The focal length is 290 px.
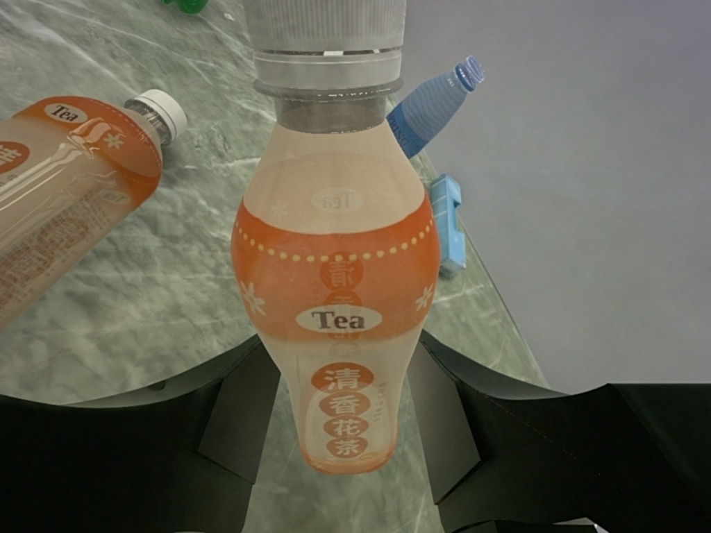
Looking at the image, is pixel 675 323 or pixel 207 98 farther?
pixel 675 323

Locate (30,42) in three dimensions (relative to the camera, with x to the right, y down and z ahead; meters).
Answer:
(-0.224, -0.154, 0.197)

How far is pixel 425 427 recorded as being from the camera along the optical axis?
0.349 ft

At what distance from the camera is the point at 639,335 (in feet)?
1.40

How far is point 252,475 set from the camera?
0.341 ft

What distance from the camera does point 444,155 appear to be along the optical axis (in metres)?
0.53

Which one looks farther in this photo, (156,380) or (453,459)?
(156,380)

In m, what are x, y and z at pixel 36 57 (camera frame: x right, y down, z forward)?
(-0.219, -0.144, 0.197)

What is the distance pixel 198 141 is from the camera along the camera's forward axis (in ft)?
0.82

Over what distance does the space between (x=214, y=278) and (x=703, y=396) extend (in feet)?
0.79

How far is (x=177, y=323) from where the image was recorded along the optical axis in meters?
0.20

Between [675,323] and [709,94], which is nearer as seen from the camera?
[709,94]

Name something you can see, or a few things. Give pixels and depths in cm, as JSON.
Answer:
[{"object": "small blue bottle", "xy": [405, 126], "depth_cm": 35.4}]

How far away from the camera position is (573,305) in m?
0.47

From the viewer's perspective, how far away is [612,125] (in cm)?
37.6

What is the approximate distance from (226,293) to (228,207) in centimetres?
7.7

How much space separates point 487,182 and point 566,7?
0.761 feet

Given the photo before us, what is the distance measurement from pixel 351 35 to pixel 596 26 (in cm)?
50.7
